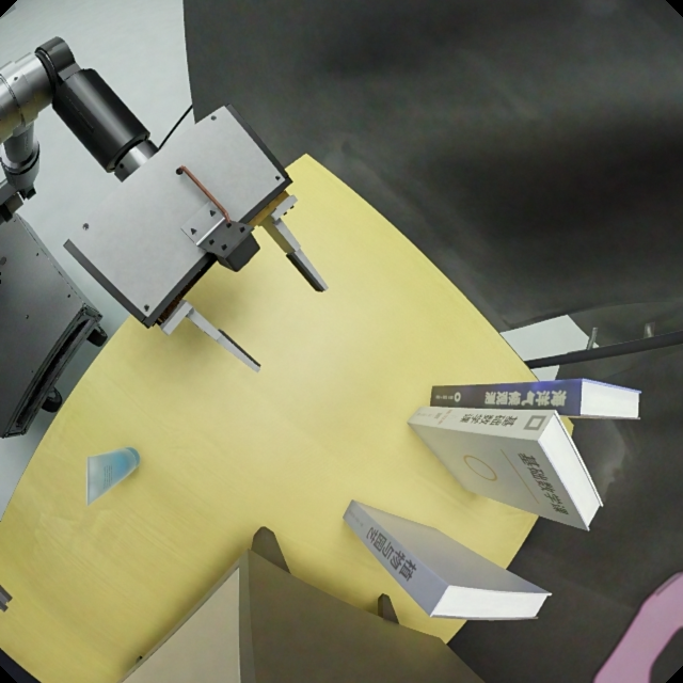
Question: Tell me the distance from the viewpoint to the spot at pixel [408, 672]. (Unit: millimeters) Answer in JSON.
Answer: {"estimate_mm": 180}

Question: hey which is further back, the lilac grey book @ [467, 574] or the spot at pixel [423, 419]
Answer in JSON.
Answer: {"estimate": "spot at pixel [423, 419]"}

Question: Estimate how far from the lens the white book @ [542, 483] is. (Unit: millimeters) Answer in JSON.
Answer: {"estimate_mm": 261}

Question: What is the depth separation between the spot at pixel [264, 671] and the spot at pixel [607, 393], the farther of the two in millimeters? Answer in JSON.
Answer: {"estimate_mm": 131}

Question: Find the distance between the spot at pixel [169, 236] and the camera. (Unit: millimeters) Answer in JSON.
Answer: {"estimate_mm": 183}

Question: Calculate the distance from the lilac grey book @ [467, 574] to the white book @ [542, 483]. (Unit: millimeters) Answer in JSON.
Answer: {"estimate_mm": 116}

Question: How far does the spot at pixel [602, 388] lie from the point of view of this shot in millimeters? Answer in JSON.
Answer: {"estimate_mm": 240}

